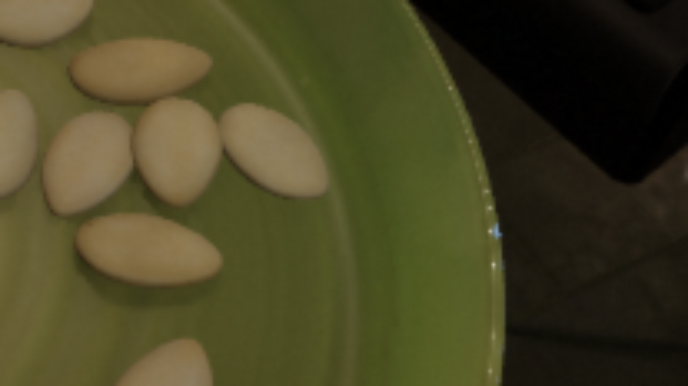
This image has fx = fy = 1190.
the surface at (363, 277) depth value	6.3 inches
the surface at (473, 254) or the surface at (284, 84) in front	The surface at (473, 254)
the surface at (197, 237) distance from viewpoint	6.2 inches
